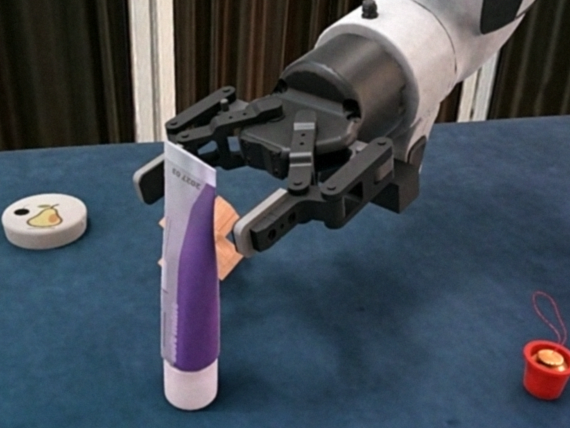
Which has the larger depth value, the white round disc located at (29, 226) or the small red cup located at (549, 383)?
I'd go with the white round disc.

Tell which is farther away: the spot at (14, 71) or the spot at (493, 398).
The spot at (14, 71) sits farther back.

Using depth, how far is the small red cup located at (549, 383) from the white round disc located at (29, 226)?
The distance is about 413 mm.

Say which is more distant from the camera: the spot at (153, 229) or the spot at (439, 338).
I'd go with the spot at (153, 229).

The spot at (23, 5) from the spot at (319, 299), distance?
Around 566 mm, point to point.

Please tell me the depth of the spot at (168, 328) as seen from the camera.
Its depth is about 394 mm.

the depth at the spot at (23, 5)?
It's about 824 mm away.

